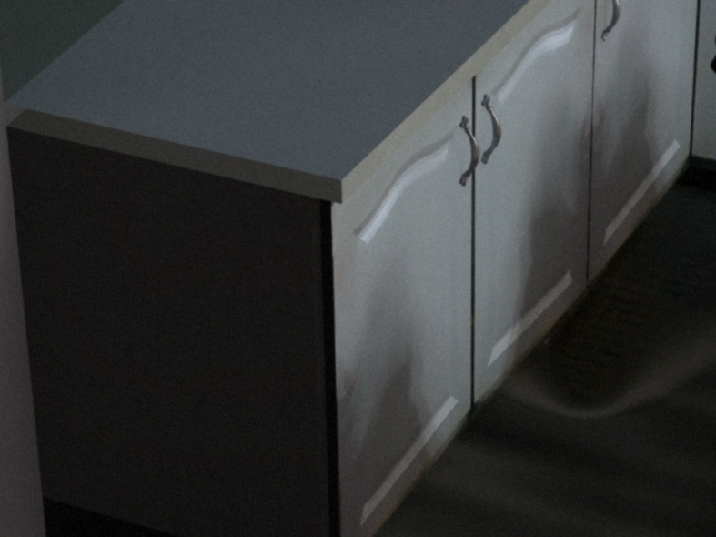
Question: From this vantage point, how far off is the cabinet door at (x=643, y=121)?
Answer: Approximately 5.03 m.

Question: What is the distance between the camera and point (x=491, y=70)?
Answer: Looks like 4.35 m.

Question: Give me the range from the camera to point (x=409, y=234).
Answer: Depth: 4.23 m.

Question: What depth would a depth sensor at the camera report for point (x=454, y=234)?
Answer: It's about 4.38 m away.

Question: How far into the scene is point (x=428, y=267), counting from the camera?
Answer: Approximately 4.32 m.

